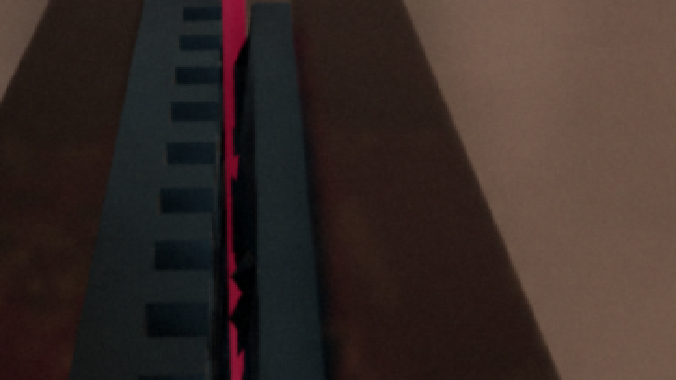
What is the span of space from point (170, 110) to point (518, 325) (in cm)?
2.1

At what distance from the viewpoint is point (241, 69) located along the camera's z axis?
0.068 m

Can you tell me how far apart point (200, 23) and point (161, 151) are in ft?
0.048

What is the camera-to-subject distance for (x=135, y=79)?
0.059 meters

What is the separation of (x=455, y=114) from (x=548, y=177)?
0.036ft

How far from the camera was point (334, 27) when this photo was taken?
0.066 m

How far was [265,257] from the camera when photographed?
0.047m

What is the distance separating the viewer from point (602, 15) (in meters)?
0.113

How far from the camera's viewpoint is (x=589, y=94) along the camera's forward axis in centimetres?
11.6

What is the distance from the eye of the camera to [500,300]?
0.044 meters

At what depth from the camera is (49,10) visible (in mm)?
68

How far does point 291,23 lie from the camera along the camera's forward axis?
0.225 feet

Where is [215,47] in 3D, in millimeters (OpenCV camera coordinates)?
(-6, -7, 65)

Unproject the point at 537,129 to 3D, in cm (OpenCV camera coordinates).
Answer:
(1.7, -0.5, 11.7)

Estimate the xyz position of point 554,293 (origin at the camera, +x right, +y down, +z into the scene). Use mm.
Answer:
(20, 9, 125)
